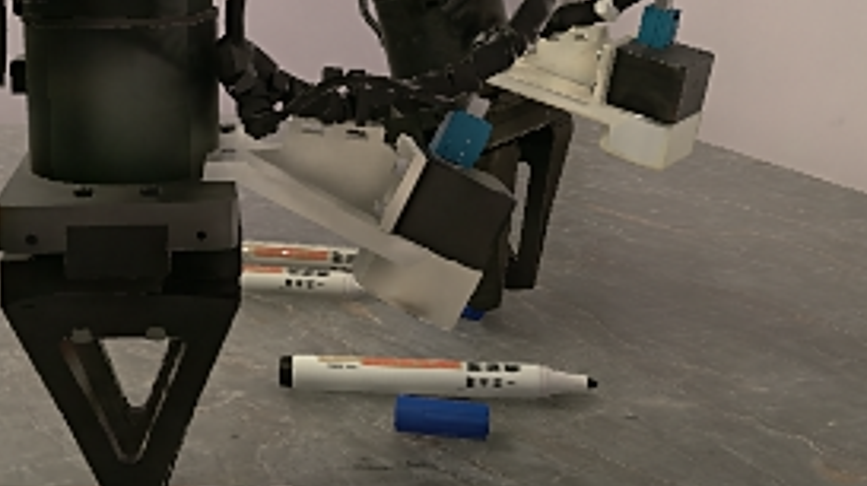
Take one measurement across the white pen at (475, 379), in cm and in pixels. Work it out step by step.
Actual size ≈ 12.6 cm
Opposite edges: (279, 371), (597, 384)
Apparent size = √((597 − 279)² + (384 − 371)²) = 318 px
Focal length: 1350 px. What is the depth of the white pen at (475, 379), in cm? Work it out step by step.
Distance = focal length × actual size / apparent size = 1350 × 12.6 / 318 = 53.5 cm
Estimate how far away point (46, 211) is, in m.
0.35
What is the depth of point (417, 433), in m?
0.50
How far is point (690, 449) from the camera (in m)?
0.49
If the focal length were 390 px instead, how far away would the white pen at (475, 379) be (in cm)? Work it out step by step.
Distance = focal length × actual size / apparent size = 390 × 12.6 / 318 = 15.5 cm
